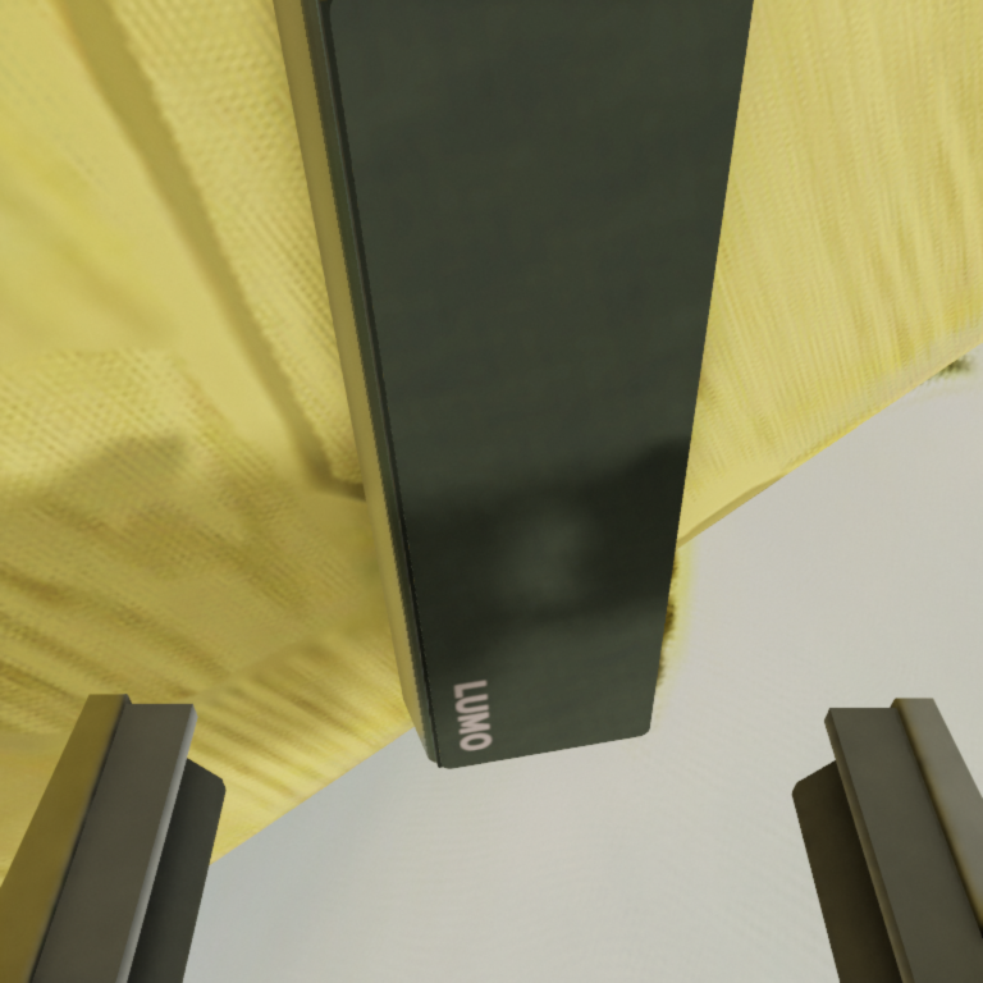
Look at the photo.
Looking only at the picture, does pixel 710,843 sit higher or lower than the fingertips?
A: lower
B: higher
A
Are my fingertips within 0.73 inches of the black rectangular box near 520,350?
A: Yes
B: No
B
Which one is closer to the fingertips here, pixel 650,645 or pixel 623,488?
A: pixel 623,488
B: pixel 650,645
A
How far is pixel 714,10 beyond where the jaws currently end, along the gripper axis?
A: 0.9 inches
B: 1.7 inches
B
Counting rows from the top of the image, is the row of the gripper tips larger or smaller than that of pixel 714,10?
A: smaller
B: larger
B
